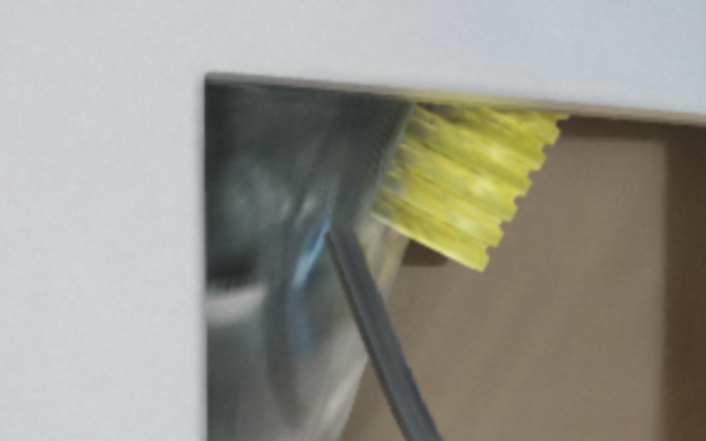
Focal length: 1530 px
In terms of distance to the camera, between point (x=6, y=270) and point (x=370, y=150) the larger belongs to point (x=370, y=150).
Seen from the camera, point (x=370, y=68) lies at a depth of 5.6 in.
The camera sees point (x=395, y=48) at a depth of 5.6 in.
